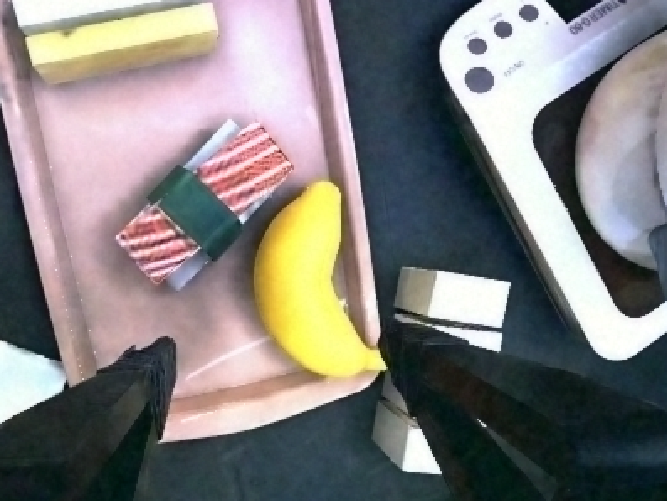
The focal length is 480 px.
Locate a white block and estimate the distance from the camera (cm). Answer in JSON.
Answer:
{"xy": [488, 306], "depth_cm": 22.8}

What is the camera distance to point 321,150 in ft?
0.79

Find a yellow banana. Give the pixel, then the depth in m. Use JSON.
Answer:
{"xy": [308, 268], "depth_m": 0.204}

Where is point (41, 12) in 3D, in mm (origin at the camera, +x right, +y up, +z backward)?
(-110, 88, -169)

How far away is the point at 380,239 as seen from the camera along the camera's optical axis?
9.95 inches

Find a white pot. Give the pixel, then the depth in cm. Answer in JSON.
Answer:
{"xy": [609, 162], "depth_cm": 21.8}

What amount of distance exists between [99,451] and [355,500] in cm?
20.3

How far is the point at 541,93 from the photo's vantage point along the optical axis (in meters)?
0.24

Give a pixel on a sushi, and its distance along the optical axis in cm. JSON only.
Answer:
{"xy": [227, 162], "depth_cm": 19.2}

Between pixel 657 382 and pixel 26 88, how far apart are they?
0.37 metres

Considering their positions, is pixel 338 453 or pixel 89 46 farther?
pixel 338 453

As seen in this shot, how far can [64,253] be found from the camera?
0.651 feet

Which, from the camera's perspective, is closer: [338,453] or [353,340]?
[353,340]

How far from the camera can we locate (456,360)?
0.11m

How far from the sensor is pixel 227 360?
0.23m

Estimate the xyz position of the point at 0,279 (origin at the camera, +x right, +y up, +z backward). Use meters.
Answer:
(-0.154, -0.014, -0.195)

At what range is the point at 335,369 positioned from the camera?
215mm

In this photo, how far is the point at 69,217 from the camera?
202 millimetres

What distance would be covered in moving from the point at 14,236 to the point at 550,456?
0.22 metres

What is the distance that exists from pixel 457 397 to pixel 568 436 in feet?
0.11
